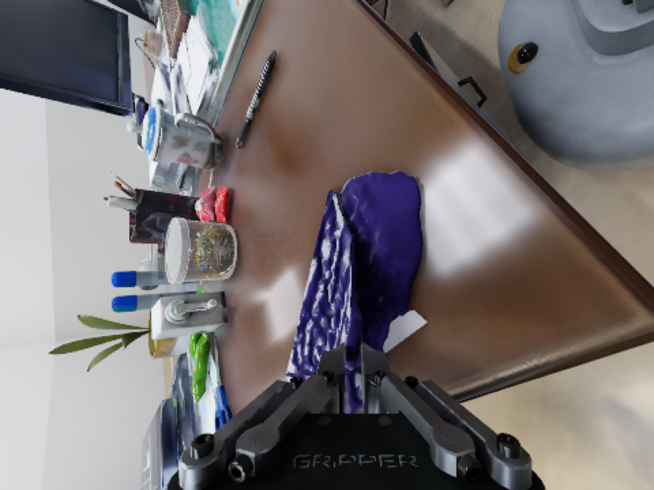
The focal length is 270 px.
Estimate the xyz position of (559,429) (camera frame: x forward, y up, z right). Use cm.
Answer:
(66.4, -49.7, 62.8)

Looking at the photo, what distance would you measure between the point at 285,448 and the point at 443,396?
0.052 meters

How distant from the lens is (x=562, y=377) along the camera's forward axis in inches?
26.12

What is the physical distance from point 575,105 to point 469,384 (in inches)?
24.40

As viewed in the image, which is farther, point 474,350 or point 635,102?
point 635,102

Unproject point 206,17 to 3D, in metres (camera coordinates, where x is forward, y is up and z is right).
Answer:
(0.549, 0.444, -0.229)

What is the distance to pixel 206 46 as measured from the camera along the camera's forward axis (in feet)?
1.650

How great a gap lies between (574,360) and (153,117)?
543 mm

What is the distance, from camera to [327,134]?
10.91 inches

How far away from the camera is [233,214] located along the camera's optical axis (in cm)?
45.6

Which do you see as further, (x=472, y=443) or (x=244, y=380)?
(x=244, y=380)

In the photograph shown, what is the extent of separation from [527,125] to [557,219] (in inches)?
23.87

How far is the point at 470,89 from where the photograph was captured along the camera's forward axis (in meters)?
0.888

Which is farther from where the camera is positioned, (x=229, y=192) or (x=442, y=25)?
(x=442, y=25)

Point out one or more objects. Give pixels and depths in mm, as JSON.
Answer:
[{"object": "clear round jar", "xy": [222, 251], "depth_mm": 418}, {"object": "white mug", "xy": [205, 147], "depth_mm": 469}, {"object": "lidded mug", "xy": [150, 120], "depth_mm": 427}]

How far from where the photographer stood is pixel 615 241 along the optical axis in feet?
1.951

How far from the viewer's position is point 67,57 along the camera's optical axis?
2.097 feet

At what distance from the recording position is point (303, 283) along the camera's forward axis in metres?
0.299
